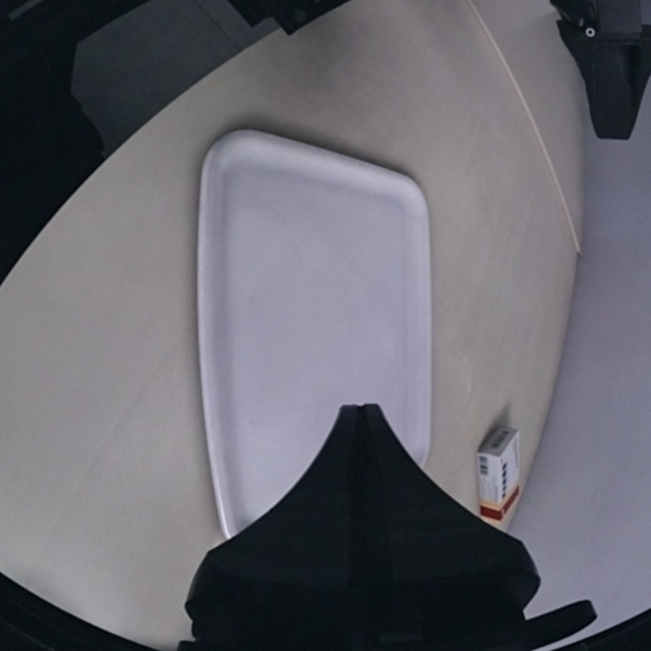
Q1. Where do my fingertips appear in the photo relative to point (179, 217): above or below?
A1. In the photo, the fingertips are below point (179, 217).

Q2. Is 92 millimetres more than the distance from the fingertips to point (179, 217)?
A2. nope

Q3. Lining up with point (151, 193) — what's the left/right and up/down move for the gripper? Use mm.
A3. 107 millimetres to the left and 70 millimetres up, then it's aligned.

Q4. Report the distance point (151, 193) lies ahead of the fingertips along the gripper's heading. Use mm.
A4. Point (151, 193) is 84 millimetres ahead.

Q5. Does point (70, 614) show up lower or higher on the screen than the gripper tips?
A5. In the 2D image, point (70, 614) appears lower than the gripper tips.

